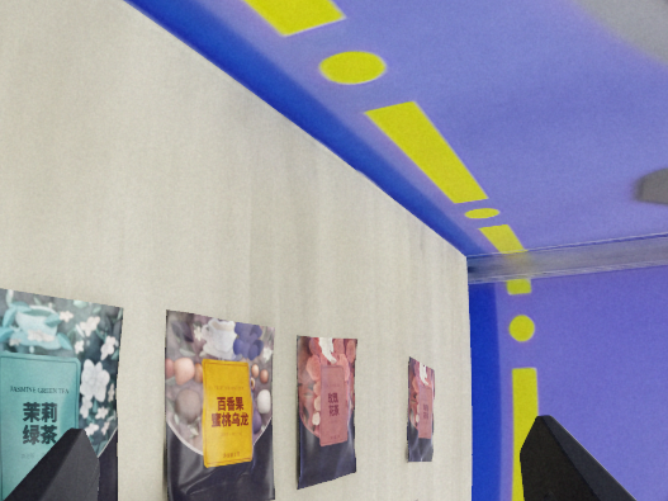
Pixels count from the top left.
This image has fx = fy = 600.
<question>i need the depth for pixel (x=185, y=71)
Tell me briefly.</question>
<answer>275mm.</answer>
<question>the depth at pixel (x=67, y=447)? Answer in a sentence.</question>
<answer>I'd say 98mm.</answer>
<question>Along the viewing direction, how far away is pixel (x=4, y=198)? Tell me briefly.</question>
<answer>Estimated at 177mm.</answer>
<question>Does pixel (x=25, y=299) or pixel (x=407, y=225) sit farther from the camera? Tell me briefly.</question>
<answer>Pixel (x=407, y=225), by depth.</answer>
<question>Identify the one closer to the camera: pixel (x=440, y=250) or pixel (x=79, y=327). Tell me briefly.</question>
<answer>Closer: pixel (x=79, y=327)</answer>
